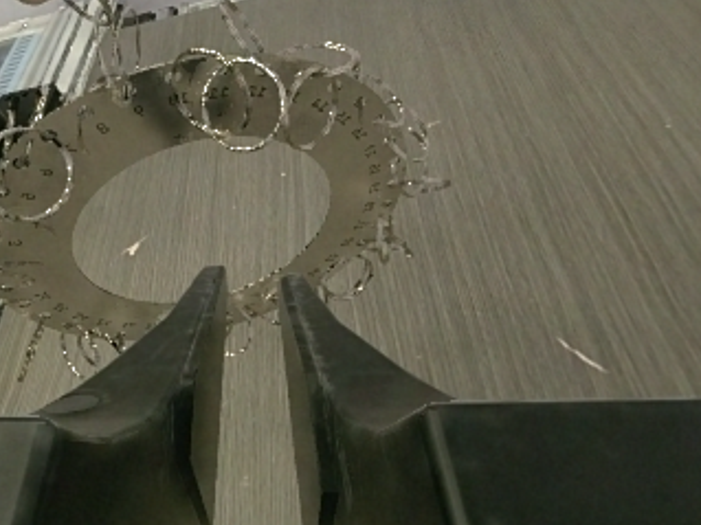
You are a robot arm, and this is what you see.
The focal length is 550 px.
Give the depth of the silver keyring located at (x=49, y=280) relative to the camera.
16.4cm
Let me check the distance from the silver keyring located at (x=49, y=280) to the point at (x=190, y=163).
28.7cm
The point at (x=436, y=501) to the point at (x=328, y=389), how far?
4.7cm
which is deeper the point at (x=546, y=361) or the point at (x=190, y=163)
the point at (x=190, y=163)
